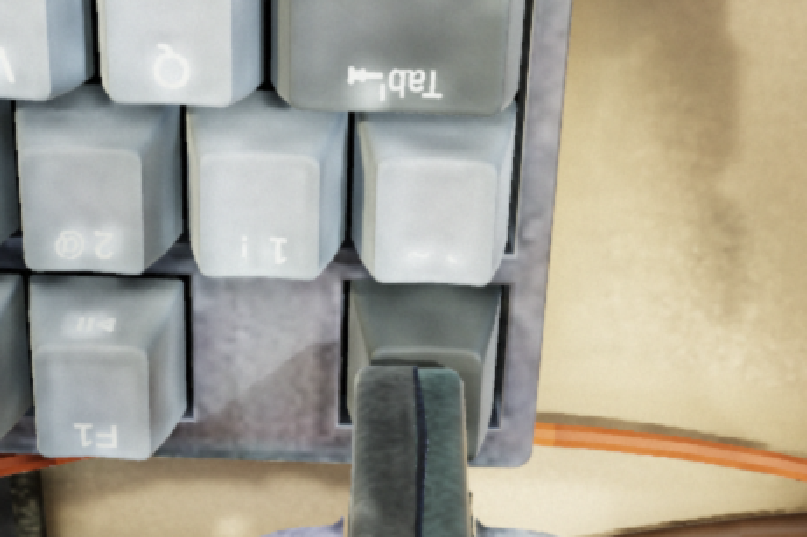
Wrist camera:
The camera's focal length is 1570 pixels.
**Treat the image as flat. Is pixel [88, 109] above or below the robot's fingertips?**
Above.

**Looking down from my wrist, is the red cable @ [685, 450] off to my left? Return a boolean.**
False

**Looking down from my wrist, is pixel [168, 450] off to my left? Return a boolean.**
True

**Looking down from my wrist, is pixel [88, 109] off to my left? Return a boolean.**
True

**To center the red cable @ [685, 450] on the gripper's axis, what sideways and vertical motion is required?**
3.9 centimeters right, 2.4 centimeters down.

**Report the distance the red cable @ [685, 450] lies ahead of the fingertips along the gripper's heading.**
2.9 centimeters.

